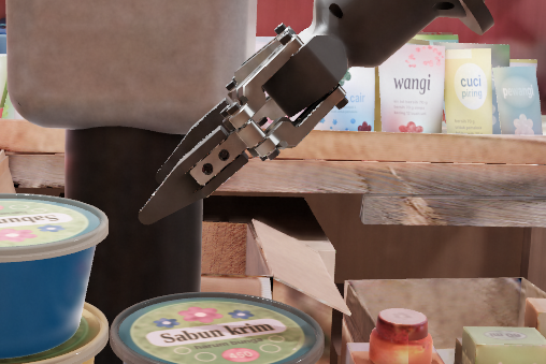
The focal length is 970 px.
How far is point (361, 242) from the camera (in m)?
2.38
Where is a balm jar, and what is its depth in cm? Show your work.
Location: (418, 359)
Edge pixels: (368, 347), (431, 354)
Apparent span = √((431 - 368)² + (354 - 347)²) = 63 px
True span ≈ 3.4 cm
Distance = focal length × true span / apparent span = 970 × 3.4 / 63 = 52.3 cm
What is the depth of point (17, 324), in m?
0.47
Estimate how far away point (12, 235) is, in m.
0.49
